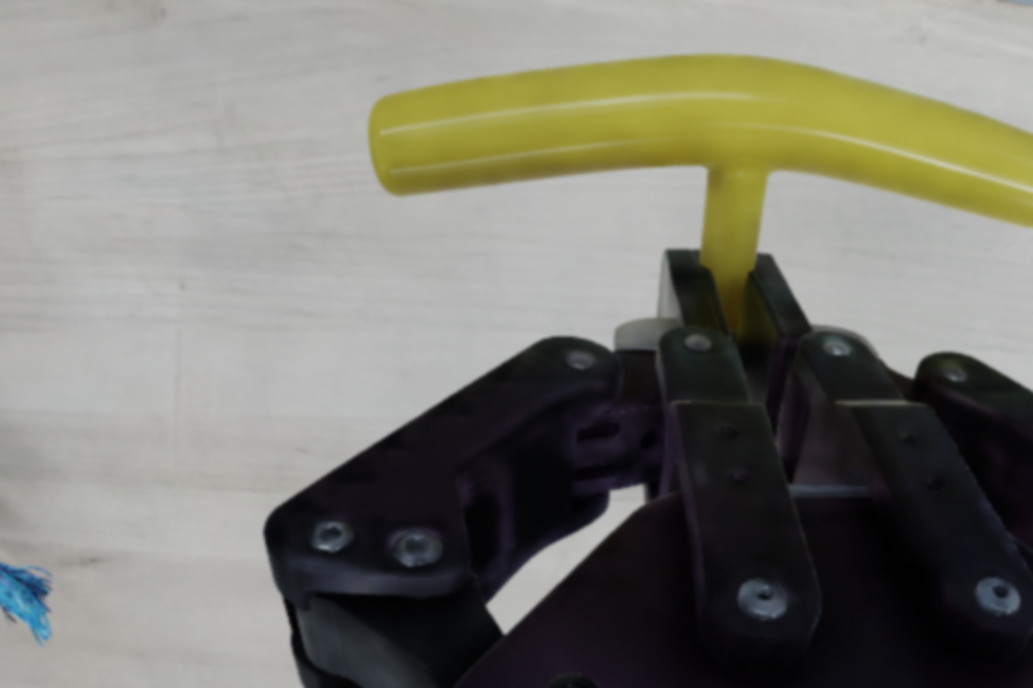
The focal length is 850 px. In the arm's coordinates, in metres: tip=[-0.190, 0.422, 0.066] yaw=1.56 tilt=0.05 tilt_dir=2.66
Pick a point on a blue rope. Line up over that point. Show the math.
Blue rope: at (2, 576)
Where the gripper would land: (633, 129)
Offset right in the image: about -0.282 m
Offset up in the image: about -0.188 m
Image right, in the arm's axes = (cos(yaw), sin(yaw)) = (cos(1.56), sin(1.56)) = (0.011, 1.000)
Image up, in the arm's axes = (-sin(yaw), cos(yaw)) = (-1.000, 0.011)
Move = offset right * image right + offset up * image up = -0.282 * (0.011, 1.000) + (-0.188) * (-1.000, 0.011) = (0.185, -0.284) m
Goal = tip + move = (-0.190, 0.422) + (0.185, -0.284) = (-0.005, 0.138) m
Distance to move = sqrt(0.185^2 + (-0.284)^2) = 0.339 m
Lined up to begin with (within 0.02 m)? 0.339 >= 0.02, so no
